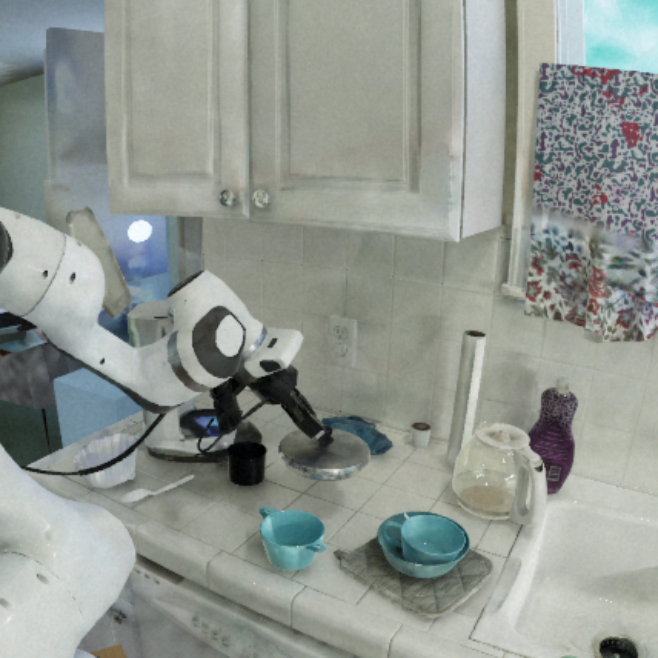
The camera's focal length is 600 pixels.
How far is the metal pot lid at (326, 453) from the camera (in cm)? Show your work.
Real size ≈ 15.1 cm
Edges: (280, 453), (370, 453)
Size in pixels = 370 − 280 = 90 px
Depth = focal length × real size ÷ size in pixels = 600 × 15.1 ÷ 90 = 100.7 cm
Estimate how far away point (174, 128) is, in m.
1.08
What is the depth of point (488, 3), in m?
0.82
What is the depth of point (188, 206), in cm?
112.1
